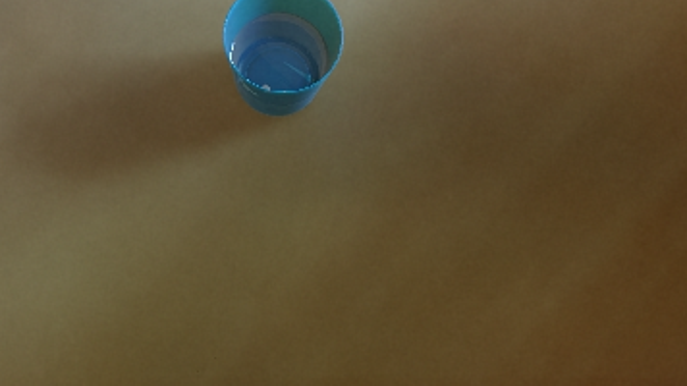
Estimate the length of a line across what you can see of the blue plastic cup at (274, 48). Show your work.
True span ≈ 7.7 cm
Edge pixels: (224, 48), (341, 48)
Span in the image = 341 - 224 = 117 px
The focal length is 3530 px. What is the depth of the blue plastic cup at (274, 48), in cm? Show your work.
Depth = focal length × true span / span in the image = 3530 × 7.7 / 117 = 232.3 cm
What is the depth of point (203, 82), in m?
2.360
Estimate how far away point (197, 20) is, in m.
2.376
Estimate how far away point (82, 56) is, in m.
2.362
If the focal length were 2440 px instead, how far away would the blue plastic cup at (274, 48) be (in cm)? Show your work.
Depth = focal length × true span / span in the image = 2440 × 7.7 / 117 = 160.6 cm
